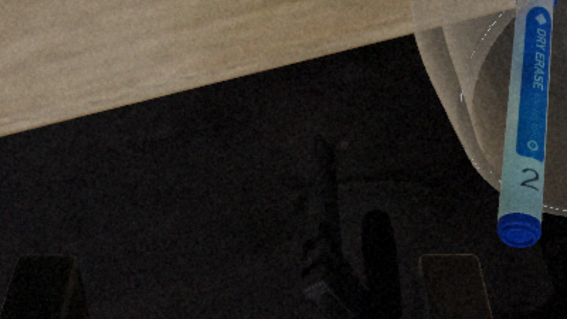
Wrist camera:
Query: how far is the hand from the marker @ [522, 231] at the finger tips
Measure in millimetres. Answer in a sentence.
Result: That's about 91 mm.
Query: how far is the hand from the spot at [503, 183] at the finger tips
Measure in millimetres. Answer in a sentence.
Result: That's about 98 mm.
